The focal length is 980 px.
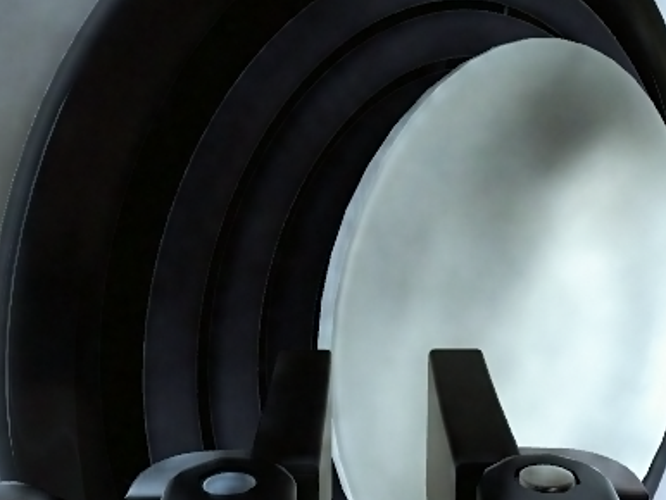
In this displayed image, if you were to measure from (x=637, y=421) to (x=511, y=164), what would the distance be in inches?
2.54

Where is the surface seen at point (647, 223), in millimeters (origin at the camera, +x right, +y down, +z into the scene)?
(67, -6, 208)

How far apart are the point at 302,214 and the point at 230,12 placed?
1.57 inches

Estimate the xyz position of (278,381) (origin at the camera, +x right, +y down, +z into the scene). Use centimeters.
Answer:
(-0.6, 1.6, 11.8)

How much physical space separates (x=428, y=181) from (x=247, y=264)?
38 mm

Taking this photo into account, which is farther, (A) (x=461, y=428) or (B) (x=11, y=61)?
(B) (x=11, y=61)

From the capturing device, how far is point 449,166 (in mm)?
177

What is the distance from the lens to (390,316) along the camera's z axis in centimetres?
17.4

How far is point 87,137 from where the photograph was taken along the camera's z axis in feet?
0.485

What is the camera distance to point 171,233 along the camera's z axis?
150 millimetres

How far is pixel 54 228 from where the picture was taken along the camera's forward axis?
5.77 inches

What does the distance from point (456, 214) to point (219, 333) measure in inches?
2.05

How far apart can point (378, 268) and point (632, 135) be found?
0.066m

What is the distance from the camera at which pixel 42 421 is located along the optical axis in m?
0.149

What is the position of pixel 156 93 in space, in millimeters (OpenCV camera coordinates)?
(-28, -24, 153)

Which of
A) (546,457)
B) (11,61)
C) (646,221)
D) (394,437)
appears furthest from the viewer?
(646,221)

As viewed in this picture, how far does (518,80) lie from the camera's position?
0.175 m

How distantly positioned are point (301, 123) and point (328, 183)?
0.47 inches

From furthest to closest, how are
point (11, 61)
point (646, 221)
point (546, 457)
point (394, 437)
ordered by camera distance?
1. point (646, 221)
2. point (394, 437)
3. point (11, 61)
4. point (546, 457)

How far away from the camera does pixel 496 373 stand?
19.5 centimetres

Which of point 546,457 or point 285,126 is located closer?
point 546,457

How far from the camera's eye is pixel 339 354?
15.3 centimetres

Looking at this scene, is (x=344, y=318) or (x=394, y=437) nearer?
(x=344, y=318)
